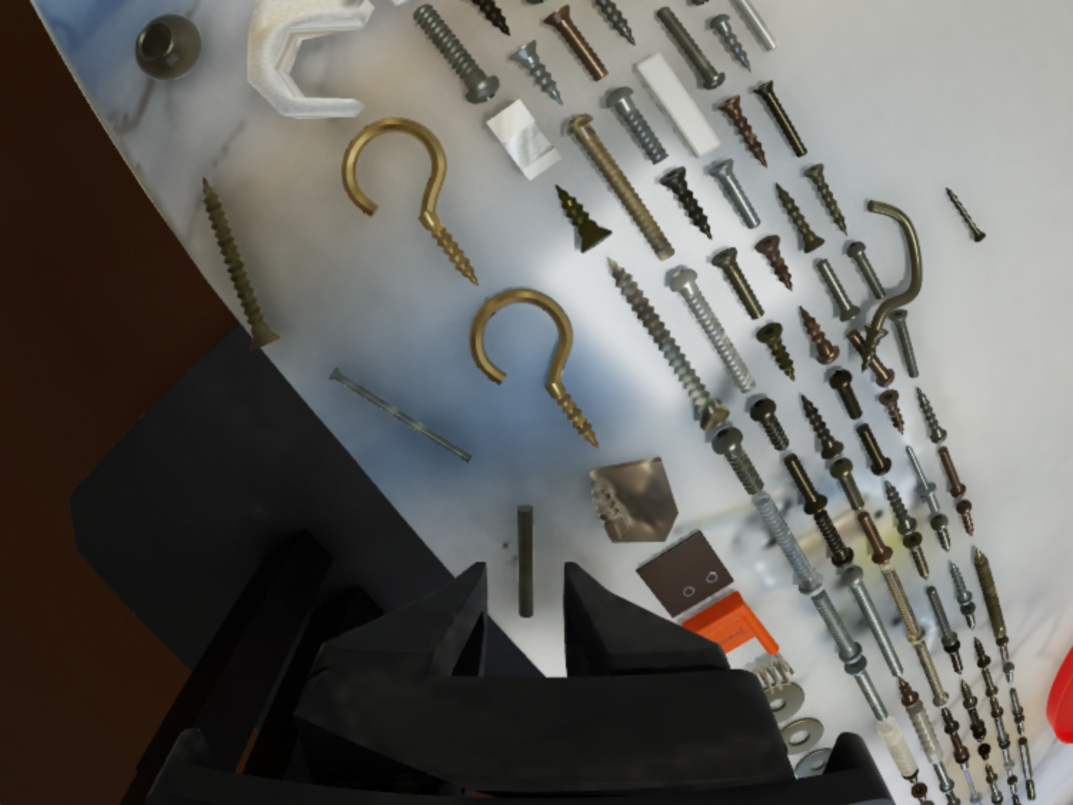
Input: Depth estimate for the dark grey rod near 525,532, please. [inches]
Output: Approximately 6.9 in.
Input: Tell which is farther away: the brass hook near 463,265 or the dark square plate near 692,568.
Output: The dark square plate is the farther one.
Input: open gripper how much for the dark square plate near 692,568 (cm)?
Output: Something like 2.2 cm.
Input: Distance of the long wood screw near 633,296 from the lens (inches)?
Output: It's about 6.0 in away.
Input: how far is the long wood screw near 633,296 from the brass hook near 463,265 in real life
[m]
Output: Looks like 0.041 m.
